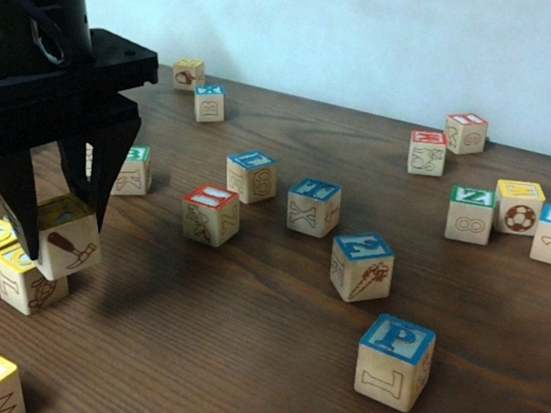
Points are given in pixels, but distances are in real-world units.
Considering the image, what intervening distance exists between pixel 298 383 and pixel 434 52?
42.8cm

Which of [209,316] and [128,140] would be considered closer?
[128,140]

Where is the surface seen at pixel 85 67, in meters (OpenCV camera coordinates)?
(-0.083, -0.061, 0.278)

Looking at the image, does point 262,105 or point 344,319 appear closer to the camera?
point 344,319

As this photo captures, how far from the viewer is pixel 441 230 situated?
18.87 inches

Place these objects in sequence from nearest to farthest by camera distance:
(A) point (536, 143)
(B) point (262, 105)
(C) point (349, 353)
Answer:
(C) point (349, 353) < (A) point (536, 143) < (B) point (262, 105)

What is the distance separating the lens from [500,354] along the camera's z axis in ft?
1.167

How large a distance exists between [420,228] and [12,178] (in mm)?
304

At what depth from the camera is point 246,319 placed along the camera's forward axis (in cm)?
37.6

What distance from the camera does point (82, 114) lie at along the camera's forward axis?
0.281 m

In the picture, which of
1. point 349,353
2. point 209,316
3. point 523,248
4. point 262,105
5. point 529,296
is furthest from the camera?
point 262,105

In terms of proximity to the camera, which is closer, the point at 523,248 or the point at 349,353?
the point at 349,353

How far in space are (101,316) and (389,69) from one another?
435 millimetres

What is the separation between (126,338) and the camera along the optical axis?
35.6 cm

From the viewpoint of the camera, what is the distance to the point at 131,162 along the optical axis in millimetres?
500

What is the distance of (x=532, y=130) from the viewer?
0.619 m

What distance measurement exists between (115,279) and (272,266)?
102 mm

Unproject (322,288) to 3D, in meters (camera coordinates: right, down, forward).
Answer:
(0.030, 0.052, 0.407)

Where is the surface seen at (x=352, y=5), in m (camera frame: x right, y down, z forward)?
(0.082, -0.214, 0.678)

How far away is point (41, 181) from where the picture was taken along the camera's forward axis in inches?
20.88

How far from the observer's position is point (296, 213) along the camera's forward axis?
463 millimetres

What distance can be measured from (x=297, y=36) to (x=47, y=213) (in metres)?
0.470

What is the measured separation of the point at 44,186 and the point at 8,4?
291 millimetres
